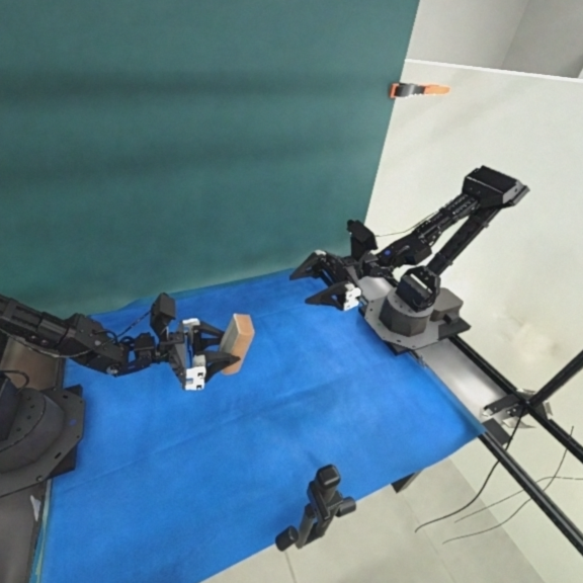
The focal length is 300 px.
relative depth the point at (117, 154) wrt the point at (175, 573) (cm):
19.6
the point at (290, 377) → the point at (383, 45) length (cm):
90.1
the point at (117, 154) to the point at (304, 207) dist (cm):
55.6
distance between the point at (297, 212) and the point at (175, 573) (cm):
90.8
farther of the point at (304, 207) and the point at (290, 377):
point at (304, 207)
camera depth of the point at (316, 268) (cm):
69.1
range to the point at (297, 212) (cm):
100.5
